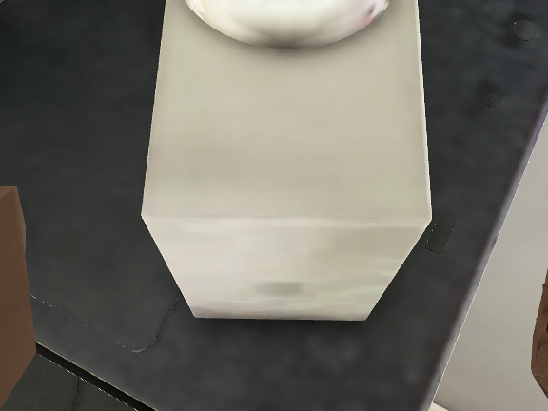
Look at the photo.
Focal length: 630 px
In the image from the wrist camera, what shift lines the gripper up on the spot at pixel 390,123? In m, please. Just the number. Use signs: + is right and up.
[+0.02, +0.01]
how far forward along the gripper's pointing direction is the spot at pixel 390,123 relative to the finger tips
In m, please. Just the number.
0.03
State the lateral offset of the spot at pixel 435,189 with respect to the gripper tips. In m, please. Just the number. Use signs: + is right.
+0.05
How far is the spot at pixel 435,189 beyond where the jaws currently end, along the gripper axis? In m, please. Just the number.
0.10
In the approach direction, what's the distance between the fingertips and the spot at pixel 280,333? In m, please. Just the number.
0.07
